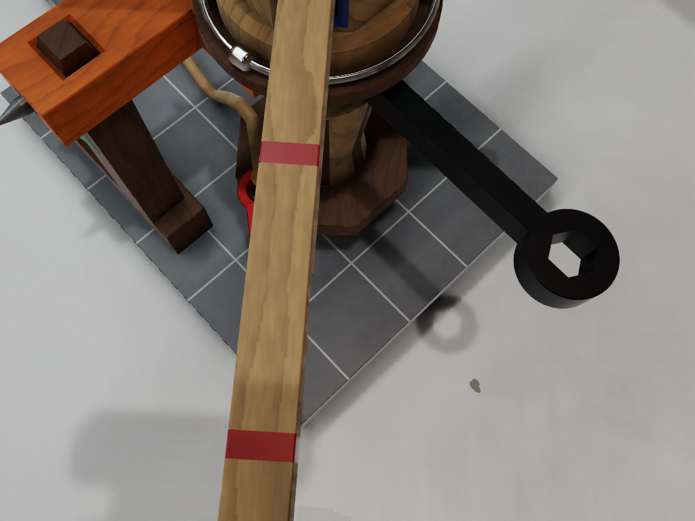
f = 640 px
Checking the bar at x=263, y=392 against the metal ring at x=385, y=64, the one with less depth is the bar.
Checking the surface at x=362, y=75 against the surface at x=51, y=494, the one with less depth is the surface at x=362, y=75.
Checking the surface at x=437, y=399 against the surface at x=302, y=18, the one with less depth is the surface at x=302, y=18.
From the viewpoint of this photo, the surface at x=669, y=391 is 0.249m away.
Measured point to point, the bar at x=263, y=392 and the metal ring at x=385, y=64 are 0.087m apart.
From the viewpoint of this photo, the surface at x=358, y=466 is 0.238m away.
